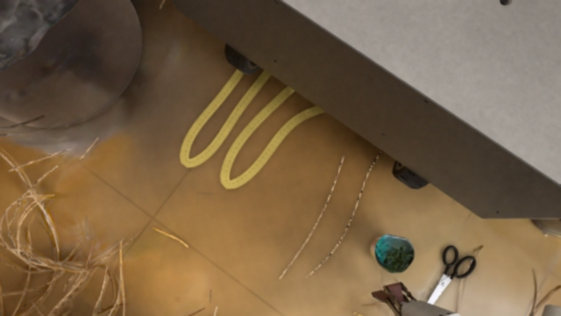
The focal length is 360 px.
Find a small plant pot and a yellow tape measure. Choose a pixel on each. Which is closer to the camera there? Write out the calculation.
Small plant pot: at (386, 246), depth ≈ 63.7 cm
Yellow tape measure: at (227, 169), depth ≈ 71.2 cm
Depths: 63.7 < 71.2
Closer: small plant pot
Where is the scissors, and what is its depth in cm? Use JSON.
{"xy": [442, 284], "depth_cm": 67.9}
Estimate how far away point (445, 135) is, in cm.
36.7
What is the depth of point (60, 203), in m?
0.697
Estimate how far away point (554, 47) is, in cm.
34.2
